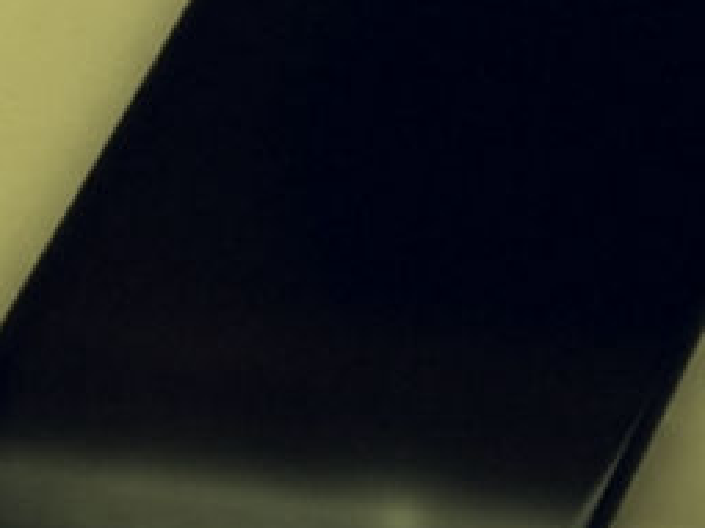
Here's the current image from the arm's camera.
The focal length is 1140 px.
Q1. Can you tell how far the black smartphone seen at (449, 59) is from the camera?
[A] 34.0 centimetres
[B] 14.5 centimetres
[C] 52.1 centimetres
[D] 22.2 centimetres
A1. [B]

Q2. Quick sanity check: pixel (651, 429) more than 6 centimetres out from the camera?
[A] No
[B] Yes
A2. [B]

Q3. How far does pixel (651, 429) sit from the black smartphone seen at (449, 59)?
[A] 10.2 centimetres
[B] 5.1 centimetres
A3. [B]

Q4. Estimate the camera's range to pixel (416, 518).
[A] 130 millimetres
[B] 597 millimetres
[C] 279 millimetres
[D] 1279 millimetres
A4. [A]

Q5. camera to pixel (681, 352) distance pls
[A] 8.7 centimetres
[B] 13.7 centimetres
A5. [B]

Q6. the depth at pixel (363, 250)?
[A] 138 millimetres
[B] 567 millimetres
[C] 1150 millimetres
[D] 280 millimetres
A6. [A]

